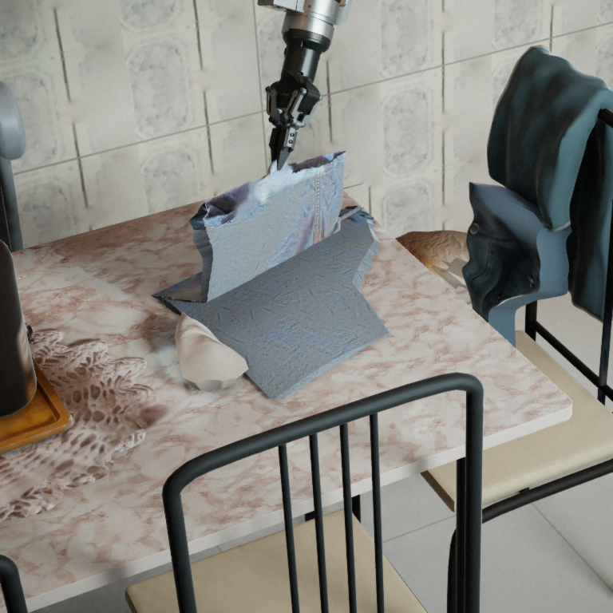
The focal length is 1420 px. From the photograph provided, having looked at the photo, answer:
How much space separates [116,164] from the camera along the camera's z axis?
3.148 metres

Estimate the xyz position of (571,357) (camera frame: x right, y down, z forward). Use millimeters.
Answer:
(484, 93, 2599)

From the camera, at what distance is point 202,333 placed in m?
2.101

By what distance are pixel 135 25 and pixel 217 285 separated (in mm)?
1093

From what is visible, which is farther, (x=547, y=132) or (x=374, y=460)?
(x=547, y=132)

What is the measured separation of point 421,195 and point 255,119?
53.2cm

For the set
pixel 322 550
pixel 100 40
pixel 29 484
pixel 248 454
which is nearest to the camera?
pixel 248 454

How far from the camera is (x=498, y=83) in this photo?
349.1 cm

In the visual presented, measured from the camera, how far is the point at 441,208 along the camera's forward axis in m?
3.611

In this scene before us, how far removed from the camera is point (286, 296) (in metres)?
2.216

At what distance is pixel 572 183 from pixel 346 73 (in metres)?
1.040

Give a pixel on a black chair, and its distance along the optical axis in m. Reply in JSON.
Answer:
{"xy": [340, 564], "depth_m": 2.197}

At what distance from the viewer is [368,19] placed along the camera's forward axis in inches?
127.64

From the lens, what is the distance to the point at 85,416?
2.000 meters

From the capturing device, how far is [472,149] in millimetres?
3559

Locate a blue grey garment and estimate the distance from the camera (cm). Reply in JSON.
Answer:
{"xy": [292, 269], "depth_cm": 228.1}

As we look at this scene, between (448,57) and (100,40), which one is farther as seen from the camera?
(448,57)

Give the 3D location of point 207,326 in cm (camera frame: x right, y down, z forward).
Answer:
(-15.0, 3.1, 216.1)

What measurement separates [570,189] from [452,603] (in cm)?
72.5
